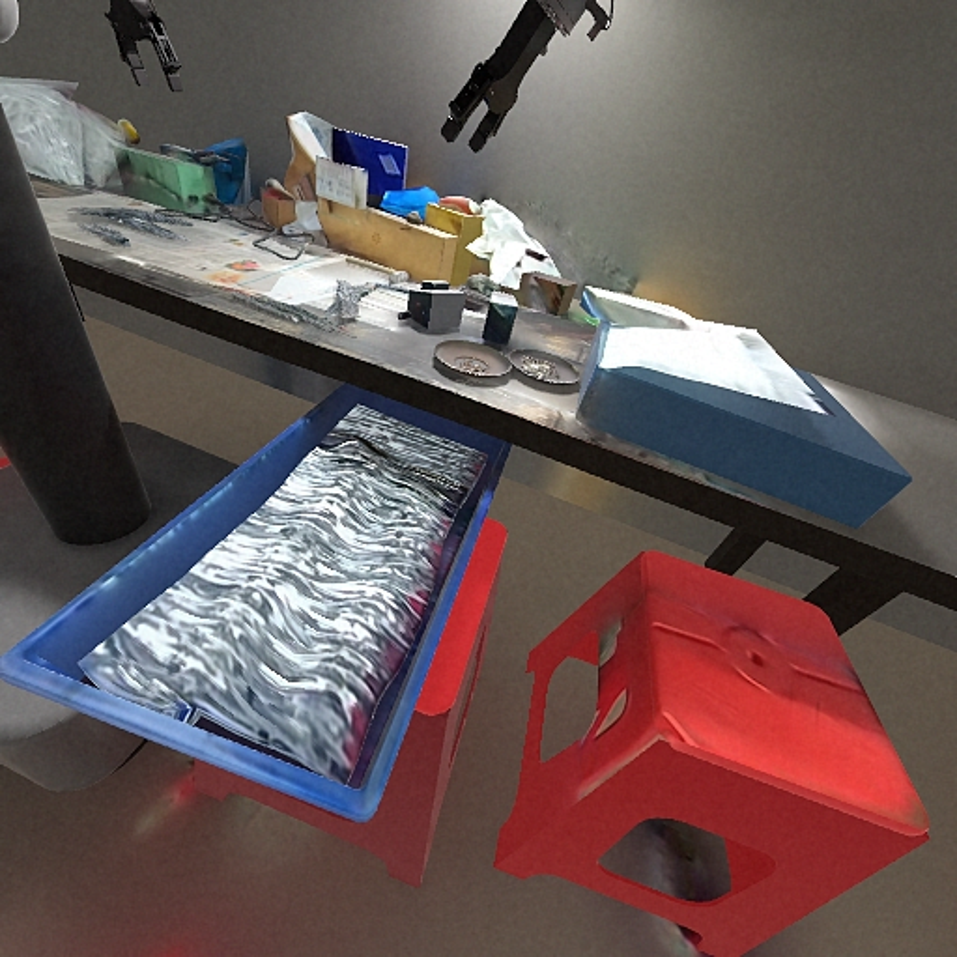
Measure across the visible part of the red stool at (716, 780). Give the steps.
Actual size ≈ 50.1 cm
Edge pixels: (669, 920), (781, 594)
Apparent size = √((781 - 669)² + (920 - 594)²) = 345 px
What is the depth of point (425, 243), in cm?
86.6
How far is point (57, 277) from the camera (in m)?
0.483
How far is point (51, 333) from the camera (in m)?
0.490
